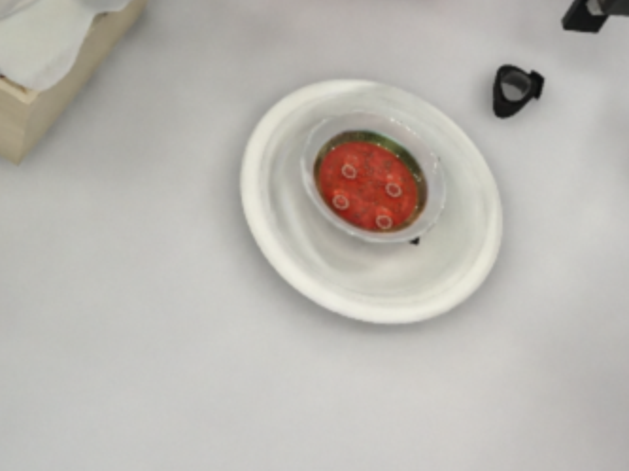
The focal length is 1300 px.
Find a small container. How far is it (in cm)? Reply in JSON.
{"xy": [344, 154], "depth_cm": 72.9}
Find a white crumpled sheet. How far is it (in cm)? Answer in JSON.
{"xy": [0, 2], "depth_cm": 67.2}
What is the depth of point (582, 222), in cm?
77.2
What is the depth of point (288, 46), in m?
0.773
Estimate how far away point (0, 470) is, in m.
0.588
